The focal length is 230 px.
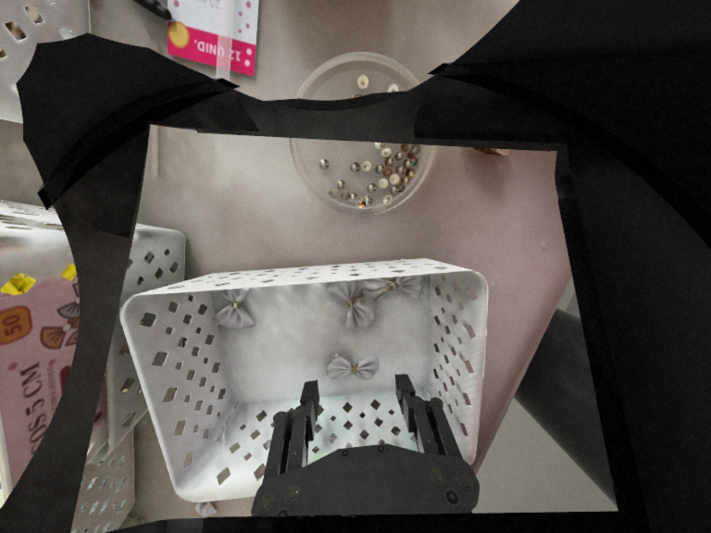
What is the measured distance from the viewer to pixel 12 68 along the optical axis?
105mm

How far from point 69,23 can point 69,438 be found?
229mm

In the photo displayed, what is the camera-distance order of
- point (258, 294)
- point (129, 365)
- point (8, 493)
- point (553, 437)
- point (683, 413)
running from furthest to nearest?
point (553, 437) > point (258, 294) > point (129, 365) > point (8, 493) > point (683, 413)

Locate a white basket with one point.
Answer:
[297,296]

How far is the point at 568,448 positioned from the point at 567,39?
318mm

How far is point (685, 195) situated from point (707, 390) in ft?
0.033

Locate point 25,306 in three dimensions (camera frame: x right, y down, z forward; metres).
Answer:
(-0.117, 0.014, 0.081)

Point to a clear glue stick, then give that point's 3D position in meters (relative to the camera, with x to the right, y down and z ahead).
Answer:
(225, 22), at (-0.075, -0.140, 0.131)

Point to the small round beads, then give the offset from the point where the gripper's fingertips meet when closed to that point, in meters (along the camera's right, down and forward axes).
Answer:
(411,154), offset (0.037, -0.161, -0.007)

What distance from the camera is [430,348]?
191mm

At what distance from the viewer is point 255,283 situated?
0.115 m

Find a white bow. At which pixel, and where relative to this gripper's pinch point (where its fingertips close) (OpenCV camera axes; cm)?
(234, 311), offset (-9.2, -5.1, 0.8)

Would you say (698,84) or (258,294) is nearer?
(698,84)

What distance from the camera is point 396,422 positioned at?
17.5 centimetres

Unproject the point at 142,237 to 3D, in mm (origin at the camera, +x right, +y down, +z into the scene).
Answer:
(-117, -16, 125)

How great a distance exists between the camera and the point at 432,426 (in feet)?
0.442

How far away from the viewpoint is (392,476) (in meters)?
0.095

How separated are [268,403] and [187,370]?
79mm

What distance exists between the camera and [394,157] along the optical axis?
157 mm

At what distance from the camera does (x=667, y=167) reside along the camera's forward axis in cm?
1.0

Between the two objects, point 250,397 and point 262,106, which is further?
point 250,397
